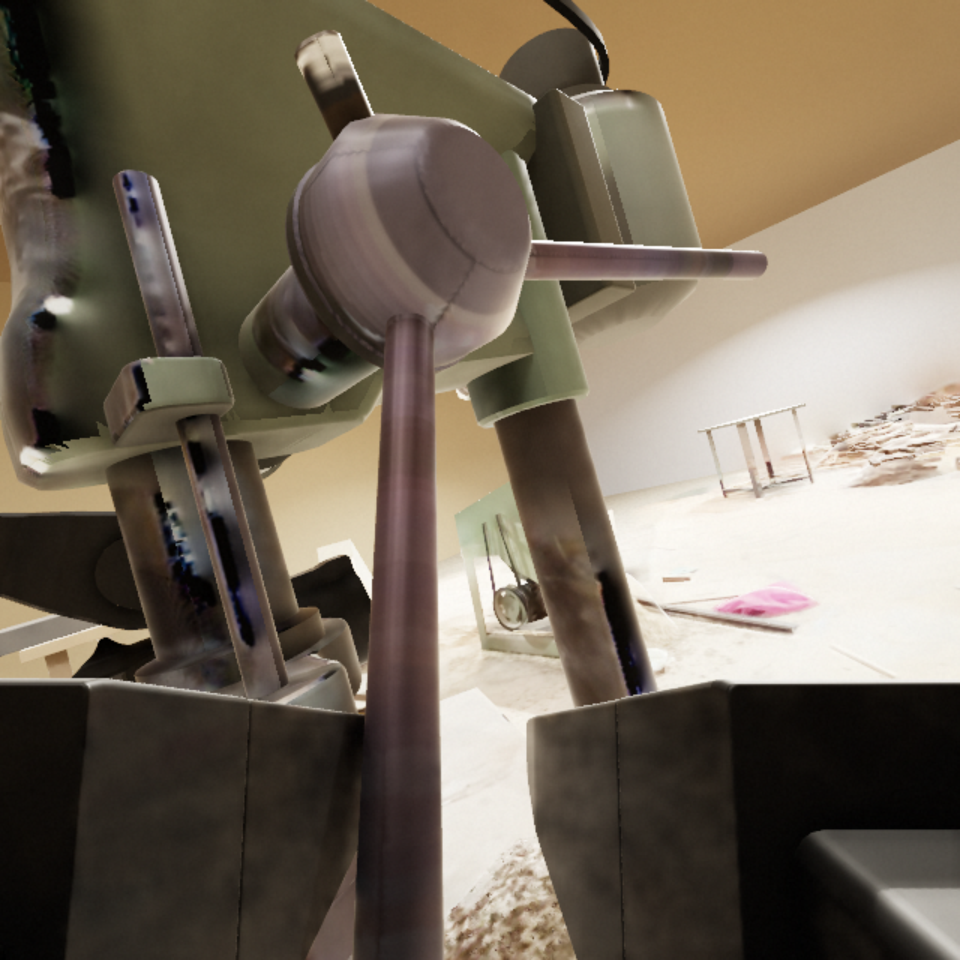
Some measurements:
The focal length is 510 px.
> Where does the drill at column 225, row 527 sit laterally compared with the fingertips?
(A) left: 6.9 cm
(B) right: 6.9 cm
A
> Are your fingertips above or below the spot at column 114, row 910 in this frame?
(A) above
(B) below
A
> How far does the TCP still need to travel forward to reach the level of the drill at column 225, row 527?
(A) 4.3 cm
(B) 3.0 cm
A
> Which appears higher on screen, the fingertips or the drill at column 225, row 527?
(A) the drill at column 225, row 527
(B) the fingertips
A
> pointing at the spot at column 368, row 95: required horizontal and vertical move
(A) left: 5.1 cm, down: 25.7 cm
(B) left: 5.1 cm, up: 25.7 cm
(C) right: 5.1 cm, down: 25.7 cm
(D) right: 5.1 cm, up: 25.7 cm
B
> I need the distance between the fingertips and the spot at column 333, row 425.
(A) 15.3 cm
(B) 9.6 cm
A
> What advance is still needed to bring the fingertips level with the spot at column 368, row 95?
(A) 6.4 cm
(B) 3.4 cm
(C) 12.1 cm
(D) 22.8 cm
C
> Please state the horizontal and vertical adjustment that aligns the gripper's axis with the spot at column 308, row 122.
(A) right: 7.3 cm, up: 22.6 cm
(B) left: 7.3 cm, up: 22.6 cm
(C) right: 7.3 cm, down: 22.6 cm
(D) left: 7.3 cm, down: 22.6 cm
B
